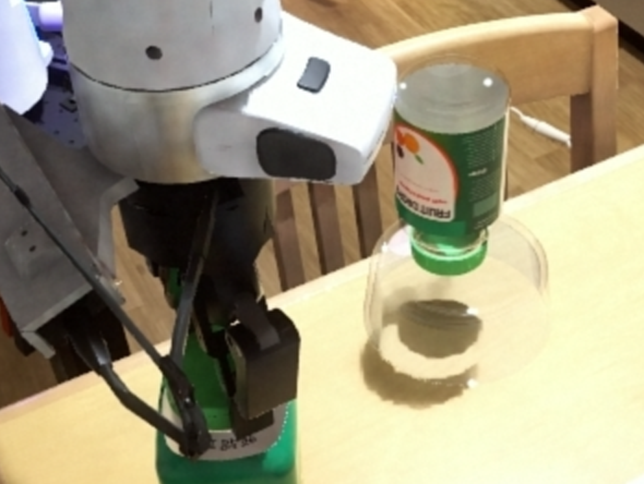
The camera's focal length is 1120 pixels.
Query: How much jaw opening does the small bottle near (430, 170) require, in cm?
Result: 7.7 cm.
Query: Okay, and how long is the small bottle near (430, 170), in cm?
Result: 15.3 cm.
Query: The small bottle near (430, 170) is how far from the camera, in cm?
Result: 76.1 cm.
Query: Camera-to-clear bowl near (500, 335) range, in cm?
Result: 82.2 cm.
